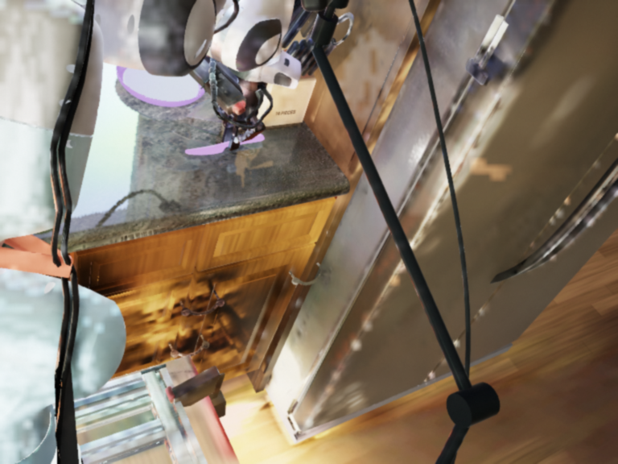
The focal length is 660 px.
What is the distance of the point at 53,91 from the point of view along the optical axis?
54.2 cm

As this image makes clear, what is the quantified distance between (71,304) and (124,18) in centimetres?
26.2

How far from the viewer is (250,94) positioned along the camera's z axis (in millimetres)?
1154

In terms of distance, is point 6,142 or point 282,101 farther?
point 282,101

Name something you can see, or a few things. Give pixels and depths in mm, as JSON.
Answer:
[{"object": "purple knife", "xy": [214, 148], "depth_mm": 1258}]

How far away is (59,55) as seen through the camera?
540 mm

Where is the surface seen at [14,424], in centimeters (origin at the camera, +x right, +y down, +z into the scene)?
(-29.1, 19.0, 64.9)

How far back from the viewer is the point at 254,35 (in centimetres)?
98.2

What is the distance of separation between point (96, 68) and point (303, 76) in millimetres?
778

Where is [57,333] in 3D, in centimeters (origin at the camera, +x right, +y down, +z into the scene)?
(-22.0, 8.9, 57.3)

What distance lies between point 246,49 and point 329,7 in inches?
7.64

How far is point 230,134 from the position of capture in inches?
50.15

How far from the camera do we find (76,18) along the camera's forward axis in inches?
21.64

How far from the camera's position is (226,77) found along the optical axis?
3.624 ft

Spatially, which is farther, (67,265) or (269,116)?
(269,116)

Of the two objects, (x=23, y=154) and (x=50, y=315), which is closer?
(x=23, y=154)

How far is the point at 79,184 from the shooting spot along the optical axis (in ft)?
1.958

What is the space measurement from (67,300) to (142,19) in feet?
0.852
